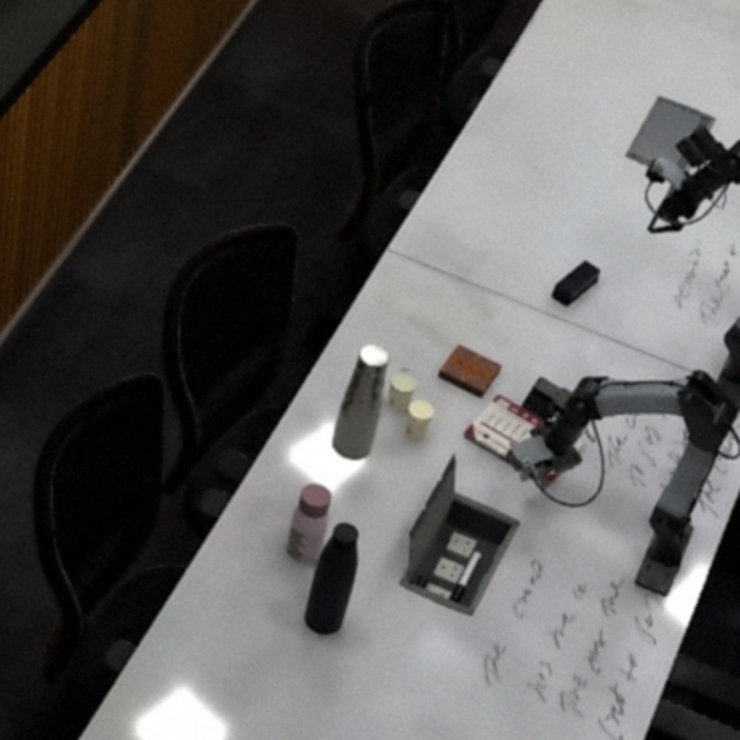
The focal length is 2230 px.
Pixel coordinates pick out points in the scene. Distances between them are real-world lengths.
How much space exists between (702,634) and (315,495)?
98.4 cm

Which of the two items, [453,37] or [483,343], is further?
[453,37]

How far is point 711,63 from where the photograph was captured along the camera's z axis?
18.479 ft

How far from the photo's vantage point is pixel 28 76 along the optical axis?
4.916 meters

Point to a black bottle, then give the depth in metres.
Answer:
[333, 606], 4.064 metres

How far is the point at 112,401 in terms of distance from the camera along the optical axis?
4.180 m

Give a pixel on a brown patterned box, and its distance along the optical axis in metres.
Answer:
(460,375), 4.647 metres

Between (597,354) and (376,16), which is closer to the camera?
(597,354)

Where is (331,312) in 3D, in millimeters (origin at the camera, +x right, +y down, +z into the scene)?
(-101, -151, 5831)

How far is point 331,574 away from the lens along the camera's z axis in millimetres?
4007

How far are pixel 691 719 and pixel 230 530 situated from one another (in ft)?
3.097

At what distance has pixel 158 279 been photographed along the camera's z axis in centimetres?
580.4

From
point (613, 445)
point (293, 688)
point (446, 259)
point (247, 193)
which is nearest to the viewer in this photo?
point (293, 688)

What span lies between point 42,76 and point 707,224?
1.564 m

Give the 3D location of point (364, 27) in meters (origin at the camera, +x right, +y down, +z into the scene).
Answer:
(-0.012, -0.792, 5.140)

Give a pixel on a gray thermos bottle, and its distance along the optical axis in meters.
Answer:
(361, 389), 4.322 meters

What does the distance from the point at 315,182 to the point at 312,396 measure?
5.673 feet

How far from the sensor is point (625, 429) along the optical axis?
4652 mm

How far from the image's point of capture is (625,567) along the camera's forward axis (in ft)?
14.370

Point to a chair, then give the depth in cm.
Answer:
[116, 432], 424.1 cm

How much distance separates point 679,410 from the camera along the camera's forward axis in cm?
412.0
